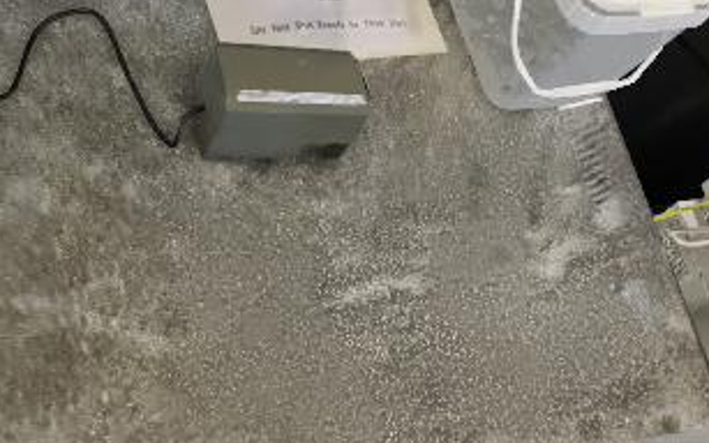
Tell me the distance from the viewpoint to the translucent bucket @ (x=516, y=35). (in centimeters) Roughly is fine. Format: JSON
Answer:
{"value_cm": 140}
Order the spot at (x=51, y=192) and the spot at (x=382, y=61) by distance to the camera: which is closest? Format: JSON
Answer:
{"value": "spot at (x=51, y=192)"}
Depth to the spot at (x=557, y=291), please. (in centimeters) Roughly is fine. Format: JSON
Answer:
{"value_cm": 144}
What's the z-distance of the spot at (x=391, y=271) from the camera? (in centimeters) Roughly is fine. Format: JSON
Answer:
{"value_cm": 137}
